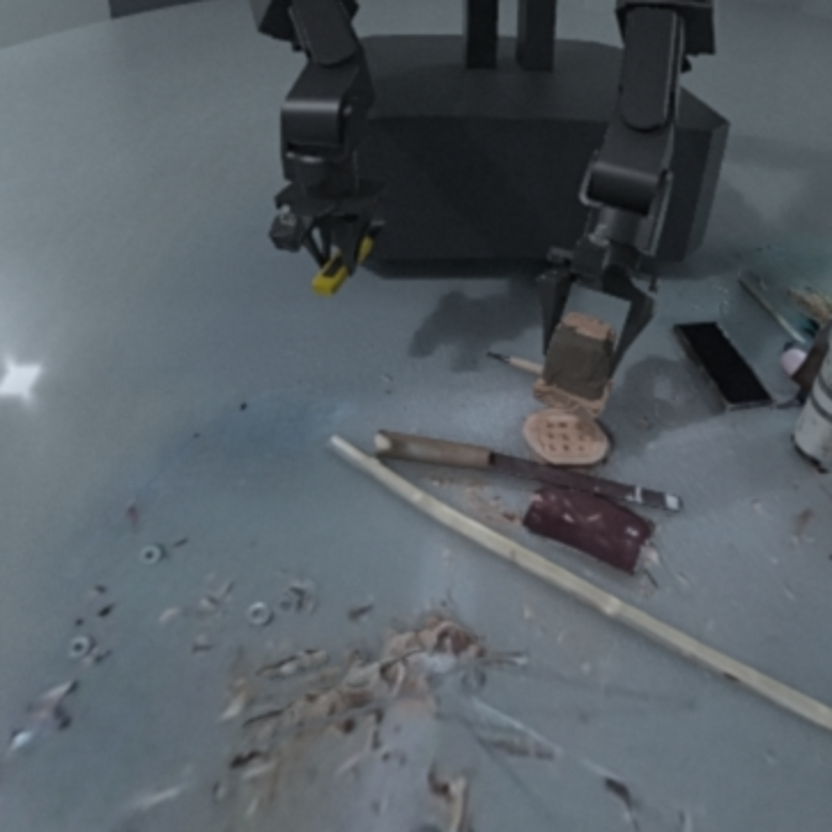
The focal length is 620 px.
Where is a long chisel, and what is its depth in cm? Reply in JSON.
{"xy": [612, 488], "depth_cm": 59.0}
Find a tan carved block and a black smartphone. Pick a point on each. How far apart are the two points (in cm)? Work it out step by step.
Tan carved block: pixel (578, 375), depth: about 55.2 cm
Black smartphone: pixel (704, 348), depth: about 75.0 cm
Difference across the image: about 24.3 cm
Depth difference = 75.0 - 55.2 = 19.8 cm
Distance = sqrt(difference across the image^2 + depth difference^2) = sqrt(24.3^2 + 19.8^2) = 31.3 cm
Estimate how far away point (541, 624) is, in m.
0.491
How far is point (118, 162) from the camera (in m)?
1.367
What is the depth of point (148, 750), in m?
0.402
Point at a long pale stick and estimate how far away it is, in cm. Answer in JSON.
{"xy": [794, 704], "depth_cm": 39.4}
